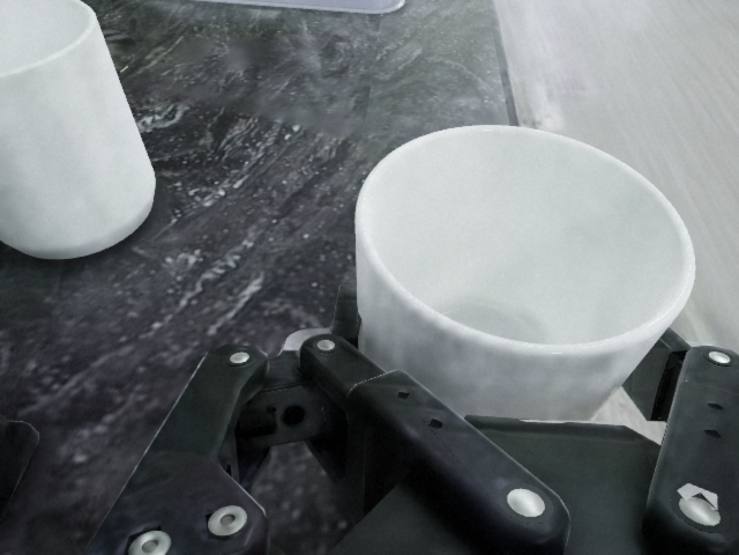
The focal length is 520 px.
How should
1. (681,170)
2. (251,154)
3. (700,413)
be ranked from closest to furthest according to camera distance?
(700,413), (251,154), (681,170)

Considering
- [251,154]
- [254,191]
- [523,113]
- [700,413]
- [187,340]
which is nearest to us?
[700,413]

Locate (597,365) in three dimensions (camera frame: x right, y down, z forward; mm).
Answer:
(45, 17, 101)

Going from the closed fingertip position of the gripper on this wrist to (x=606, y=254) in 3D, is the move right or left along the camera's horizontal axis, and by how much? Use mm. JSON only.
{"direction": "right", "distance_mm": 34}

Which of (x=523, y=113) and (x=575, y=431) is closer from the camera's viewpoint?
(x=575, y=431)

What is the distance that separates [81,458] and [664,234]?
0.635 ft

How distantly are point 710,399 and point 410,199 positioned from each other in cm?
9.1

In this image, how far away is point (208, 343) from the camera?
0.687 feet

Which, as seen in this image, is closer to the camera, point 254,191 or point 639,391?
point 639,391

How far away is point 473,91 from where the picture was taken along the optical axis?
34.0 centimetres

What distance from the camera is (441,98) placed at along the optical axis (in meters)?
0.334

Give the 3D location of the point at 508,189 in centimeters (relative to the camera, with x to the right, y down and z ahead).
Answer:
(4.4, -2.8, 16.1)

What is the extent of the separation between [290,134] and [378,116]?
0.056 meters

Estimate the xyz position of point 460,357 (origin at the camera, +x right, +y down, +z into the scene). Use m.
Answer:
(0.018, 0.016, 0.105)

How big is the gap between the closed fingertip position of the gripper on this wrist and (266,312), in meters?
0.093

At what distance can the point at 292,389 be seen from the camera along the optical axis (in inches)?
4.47

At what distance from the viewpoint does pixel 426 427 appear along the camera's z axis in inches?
3.34

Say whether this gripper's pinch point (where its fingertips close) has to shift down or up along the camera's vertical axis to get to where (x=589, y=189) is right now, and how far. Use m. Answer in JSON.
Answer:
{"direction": "up", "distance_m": 0.034}

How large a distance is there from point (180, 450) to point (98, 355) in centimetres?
14.2

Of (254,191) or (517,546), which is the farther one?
(254,191)

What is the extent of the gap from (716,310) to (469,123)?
131.9 centimetres

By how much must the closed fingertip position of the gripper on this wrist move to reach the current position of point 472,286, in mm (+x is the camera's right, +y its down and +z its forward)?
(4, -5, 25)

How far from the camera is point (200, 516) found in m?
0.073

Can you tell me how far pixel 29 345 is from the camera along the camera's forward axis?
20.8cm

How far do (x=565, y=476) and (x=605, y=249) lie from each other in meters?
0.086

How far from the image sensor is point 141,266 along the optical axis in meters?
0.237

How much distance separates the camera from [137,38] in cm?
38.9
